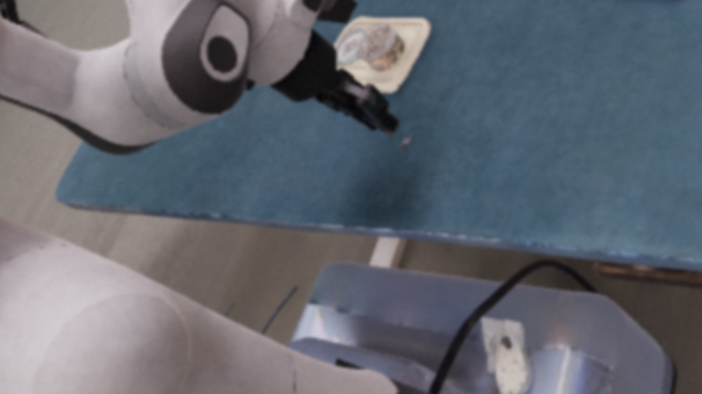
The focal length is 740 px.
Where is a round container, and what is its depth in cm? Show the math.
Position in the image: (384, 57)
Opposite edges: (366, 62), (396, 31)
Size in pixels = √((396 - 366)² + (62 - 31)²) = 43 px
Real size ≈ 5.9 cm
Depth = focal length · real size / size in pixels = 740 · 5.9 / 43 = 101.5 cm
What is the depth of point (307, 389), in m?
0.617
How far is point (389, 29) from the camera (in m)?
1.025
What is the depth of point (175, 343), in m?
0.446
